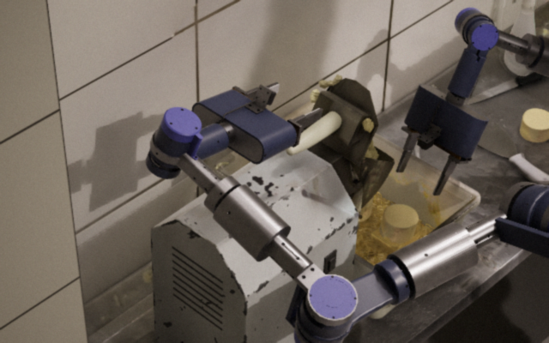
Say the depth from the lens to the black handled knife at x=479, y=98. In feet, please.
10.5 feet.

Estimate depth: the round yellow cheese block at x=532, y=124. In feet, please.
10.0 feet.

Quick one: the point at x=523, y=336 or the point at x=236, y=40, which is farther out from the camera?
The point at x=523, y=336.

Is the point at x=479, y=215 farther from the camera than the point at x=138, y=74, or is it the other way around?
The point at x=479, y=215.

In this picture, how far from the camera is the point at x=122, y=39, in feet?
7.8 feet.

